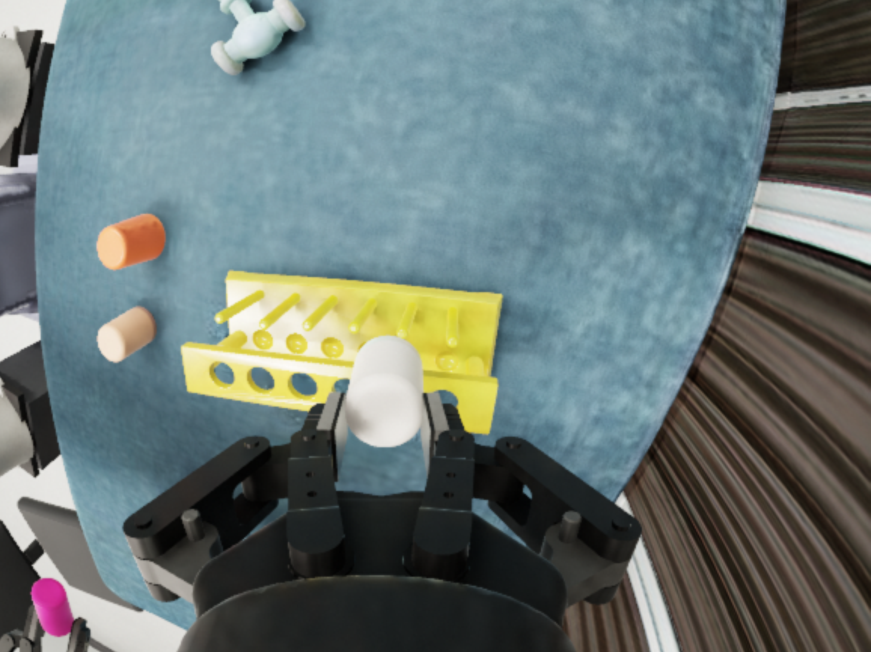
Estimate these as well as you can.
Lateral offset direction of the peach cylinder near (130,336) relative to the TCP: left or right? Answer: left
How far above or below the gripper's pointing line is the toy hammer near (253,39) in the wrist camera image in centimeters? Number only. Use signs: + is down. Answer: -22.7
Would you say the yellow test tube rack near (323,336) is less than 8 cm from the gripper's fingertips? Answer: No.
What lateral offset separates the toy hammer from the gripper's fingertips in centimeters? Number only. Use signs: + is right. Answer: -9.9
how far forward along the tool axis is the toy hammer relative to the finger tips
[centimeters] Number only. Answer: 15.4
What forward advance puts the fingertips level with the peach cylinder near (130,336) in centimeters? Number only. Answer: 18.3
